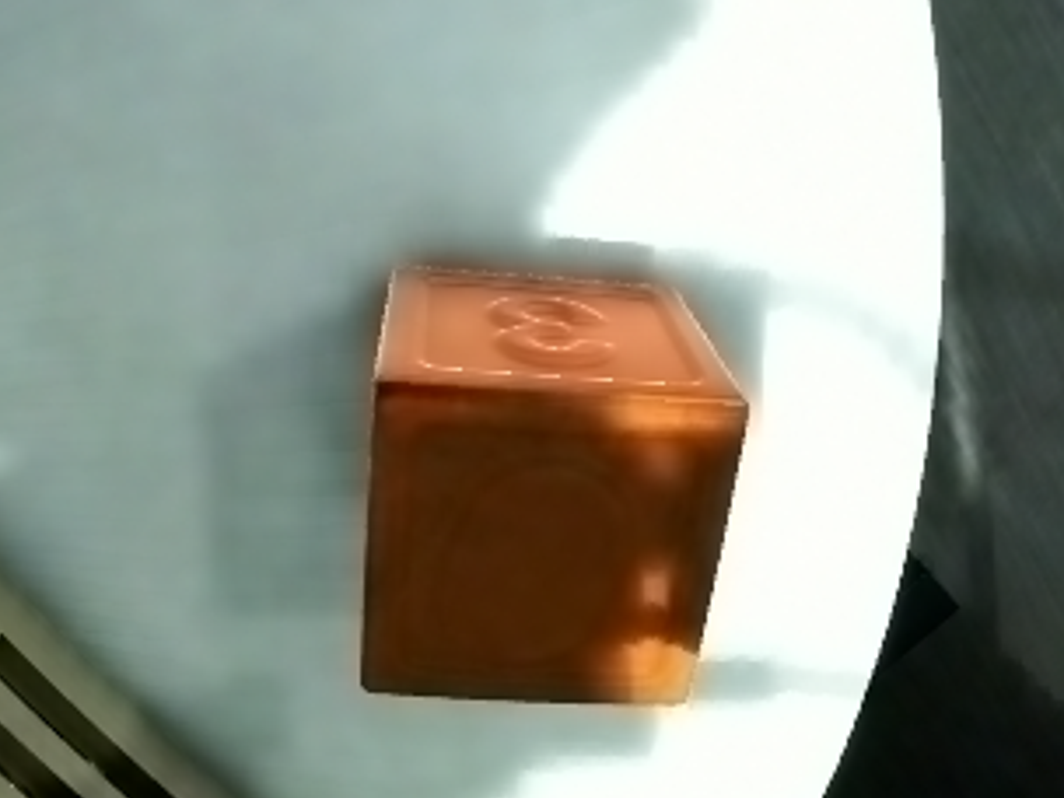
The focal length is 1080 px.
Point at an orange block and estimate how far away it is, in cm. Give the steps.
Location: (540, 533)
Edge pixels: (368, 478), (731, 501)
Size in pixels = √((731 − 368)² + (501 − 478)²) = 364 px
True size ≈ 5.2 cm
Distance = focal length × true size / size in pixels = 1080 × 5.2 / 364 = 15.4 cm
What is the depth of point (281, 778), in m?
0.23
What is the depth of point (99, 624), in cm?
21.8
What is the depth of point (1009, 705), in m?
1.13
